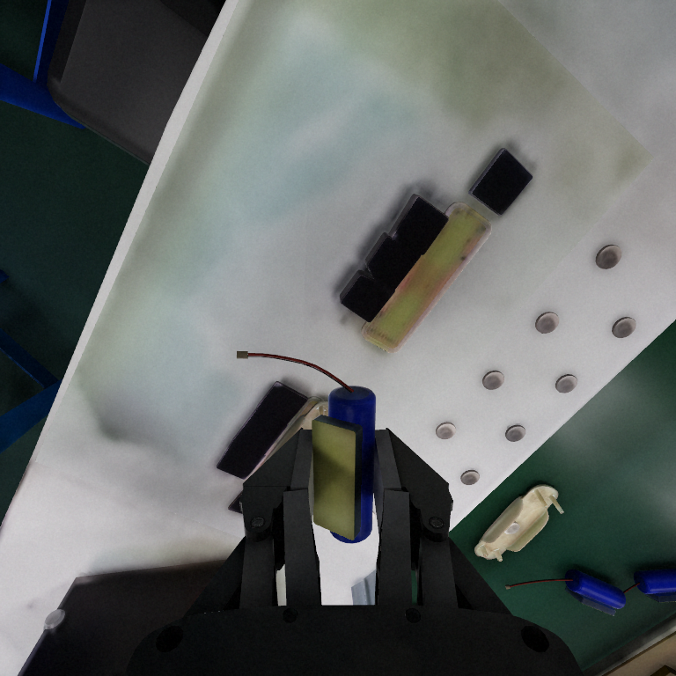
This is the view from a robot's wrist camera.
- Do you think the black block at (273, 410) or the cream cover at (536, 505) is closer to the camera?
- The black block
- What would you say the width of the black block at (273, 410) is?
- 2.7cm
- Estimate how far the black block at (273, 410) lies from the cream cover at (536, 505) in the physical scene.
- 25.1cm
